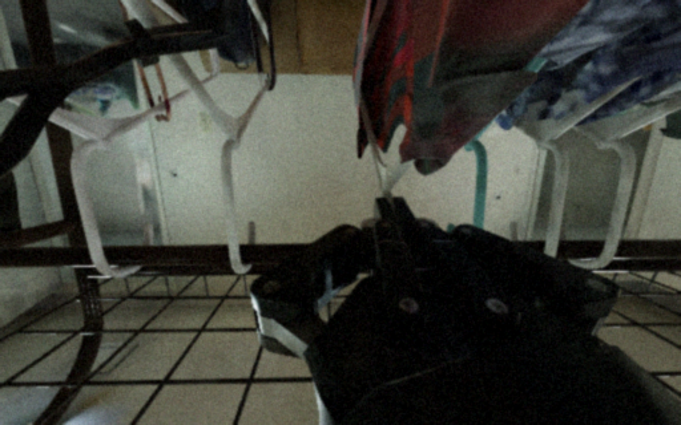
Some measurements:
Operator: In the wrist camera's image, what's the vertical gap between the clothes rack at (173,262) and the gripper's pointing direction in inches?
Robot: 1.9 inches down.
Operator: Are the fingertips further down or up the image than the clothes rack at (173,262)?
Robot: Up.
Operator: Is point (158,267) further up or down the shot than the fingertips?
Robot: Down.
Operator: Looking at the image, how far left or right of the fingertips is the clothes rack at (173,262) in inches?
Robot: 6.4 inches left.
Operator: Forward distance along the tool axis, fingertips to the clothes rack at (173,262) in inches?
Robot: 0.3 inches.
